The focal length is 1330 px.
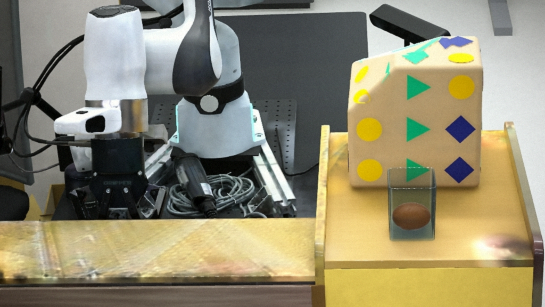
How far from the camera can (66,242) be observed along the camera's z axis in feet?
5.814

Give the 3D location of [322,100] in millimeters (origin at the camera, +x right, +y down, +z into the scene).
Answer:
(109, -114, 2873)

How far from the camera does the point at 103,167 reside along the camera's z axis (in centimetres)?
184.3

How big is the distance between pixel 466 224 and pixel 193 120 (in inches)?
35.22

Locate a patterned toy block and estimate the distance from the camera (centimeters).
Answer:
[438,130], 177.9 centimeters

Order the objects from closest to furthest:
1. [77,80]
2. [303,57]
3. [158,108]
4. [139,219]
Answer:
[139,219] < [158,108] < [303,57] < [77,80]

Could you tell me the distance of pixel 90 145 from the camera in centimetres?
187.0

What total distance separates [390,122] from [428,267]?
0.226 meters

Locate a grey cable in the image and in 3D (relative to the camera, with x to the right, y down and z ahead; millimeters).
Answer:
(233, 181), at (-73, 52, 2478)

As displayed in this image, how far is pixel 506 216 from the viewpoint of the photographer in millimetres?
1738

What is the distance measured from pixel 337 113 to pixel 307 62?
308mm

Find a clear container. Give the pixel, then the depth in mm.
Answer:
(408,223), 1679 mm

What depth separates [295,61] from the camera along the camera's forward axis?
3090 millimetres

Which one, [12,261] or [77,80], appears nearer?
[12,261]

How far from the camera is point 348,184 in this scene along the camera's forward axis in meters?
1.842

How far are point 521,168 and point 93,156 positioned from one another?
1.945ft

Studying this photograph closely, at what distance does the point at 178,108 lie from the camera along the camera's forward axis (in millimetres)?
2536

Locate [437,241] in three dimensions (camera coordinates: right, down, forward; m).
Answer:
(0.210, 0.111, 1.688)

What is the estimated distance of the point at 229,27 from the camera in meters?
2.482

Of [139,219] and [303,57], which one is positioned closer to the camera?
[139,219]
